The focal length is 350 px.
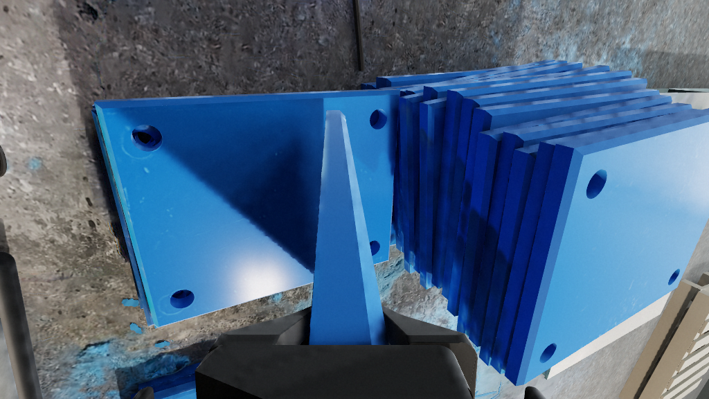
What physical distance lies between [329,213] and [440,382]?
14.6cm

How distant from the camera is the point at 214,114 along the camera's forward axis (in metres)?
0.53

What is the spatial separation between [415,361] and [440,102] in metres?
0.55

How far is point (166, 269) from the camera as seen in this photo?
586 mm

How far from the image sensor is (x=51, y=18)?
560mm

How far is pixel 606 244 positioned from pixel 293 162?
19.87 inches

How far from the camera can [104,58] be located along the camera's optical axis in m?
0.61

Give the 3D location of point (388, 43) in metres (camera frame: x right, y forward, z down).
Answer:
(0.084, 0.851, -0.381)

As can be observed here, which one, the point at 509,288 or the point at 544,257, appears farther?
the point at 509,288

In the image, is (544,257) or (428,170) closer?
(544,257)

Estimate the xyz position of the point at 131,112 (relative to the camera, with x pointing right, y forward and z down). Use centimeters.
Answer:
(-30.9, 48.4, -12.0)

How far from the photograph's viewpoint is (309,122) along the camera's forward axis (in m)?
0.61

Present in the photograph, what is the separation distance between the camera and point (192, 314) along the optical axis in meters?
0.64

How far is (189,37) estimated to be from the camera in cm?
65.6

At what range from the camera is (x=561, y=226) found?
1.420ft

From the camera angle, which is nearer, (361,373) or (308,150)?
(361,373)

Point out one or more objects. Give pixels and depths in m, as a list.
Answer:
- blue plastic plate (338, 222): 0.210 m

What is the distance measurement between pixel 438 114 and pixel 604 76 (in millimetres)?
406
